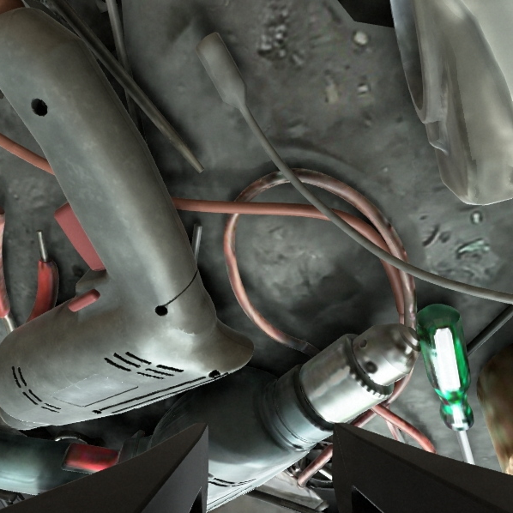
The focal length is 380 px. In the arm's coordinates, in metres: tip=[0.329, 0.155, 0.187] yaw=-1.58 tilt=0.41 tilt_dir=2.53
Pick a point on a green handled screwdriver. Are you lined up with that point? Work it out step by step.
Green handled screwdriver: at (437, 329)
Where the gripper would land: (313, 235)
Gap right in the picture ≈ 0.065 m
Gap up in the picture ≈ -0.034 m
Picture right, in the arm's axes = (cos(yaw), sin(yaw)) = (cos(-1.58), sin(-1.58)) = (-0.009, -1.000)
Picture up, in the arm's axes = (-sin(yaw), cos(yaw)) = (1.000, -0.009)
Move = gap right · picture right + gap up · picture up = 0.065 · (-0.009, -1.000) + (-0.034) · (1.000, -0.009) = (-0.035, -0.065) m
New position = tip + move = (0.329, 0.155) + (-0.035, -0.065) = (0.294, 0.090) m
Distance to move = √((-0.035)² + (-0.065)²) = 0.074 m
Lined up (within 0.02 m)? 0.074 ≥ 0.02, so no
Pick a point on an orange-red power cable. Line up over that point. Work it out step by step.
Orange-red power cable: at (256, 208)
Where the gripper would land: (313, 235)
Gap right in the picture ≈ -0.029 m
Gap up in the picture ≈ 0.017 m
Picture right, in the arm's axes = (cos(yaw), sin(yaw)) = (cos(-1.58), sin(-1.58)) = (-0.009, -1.000)
Picture up, in the arm's axes = (-sin(yaw), cos(yaw)) = (1.000, -0.009)
Move = gap right · picture right + gap up · picture up = -0.029 · (-0.009, -1.000) + 0.017 · (1.000, -0.009) = (0.017, 0.029) m
New position = tip + move = (0.329, 0.155) + (0.017, 0.029) = (0.346, 0.184) m
Distance to move = √(0.017² + 0.029²) = 0.034 m
Lined up already (within 0.02 m)? 0.034 ≥ 0.02, so no
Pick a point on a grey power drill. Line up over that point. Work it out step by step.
Grey power drill: at (117, 340)
Where the gripper would land: (313, 235)
Gap right in the picture ≈ -0.090 m
Gap up in the picture ≈ -0.042 m
Picture right, in the arm's axes = (cos(yaw), sin(yaw)) = (cos(-1.58), sin(-1.58)) = (-0.009, -1.000)
Picture up, in the arm's axes = (-sin(yaw), cos(yaw)) = (1.000, -0.009)
Move = gap right · picture right + gap up · picture up = -0.090 · (-0.009, -1.000) + (-0.042) · (1.000, -0.009) = (-0.041, 0.090) m
New position = tip + move = (0.329, 0.155) + (-0.041, 0.090) = (0.288, 0.245) m
Distance to move = √((-0.041)² + 0.090²) = 0.099 m
Lined up already (within 0.02 m)? 0.099 ≥ 0.02, so no
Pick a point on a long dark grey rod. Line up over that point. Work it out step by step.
Long dark grey rod: at (79, 26)
Where the gripper would land: (313, 235)
Gap right in the picture ≈ -0.117 m
Gap up in the picture ≈ 0.098 m
Picture right, in the arm's axes = (cos(yaw), sin(yaw)) = (cos(-1.58), sin(-1.58)) = (-0.009, -1.000)
Picture up, in the arm's axes = (-sin(yaw), cos(yaw)) = (1.000, -0.009)
Move = gap right · picture right + gap up · picture up = -0.117 · (-0.009, -1.000) + 0.098 · (1.000, -0.009) = (0.099, 0.116) m
New position = tip + move = (0.329, 0.155) + (0.099, 0.116) = (0.428, 0.271) m
Distance to move = √(0.099² + 0.116²) = 0.153 m
Lined up already (within 0.02 m)? 0.153 ≥ 0.02, so no
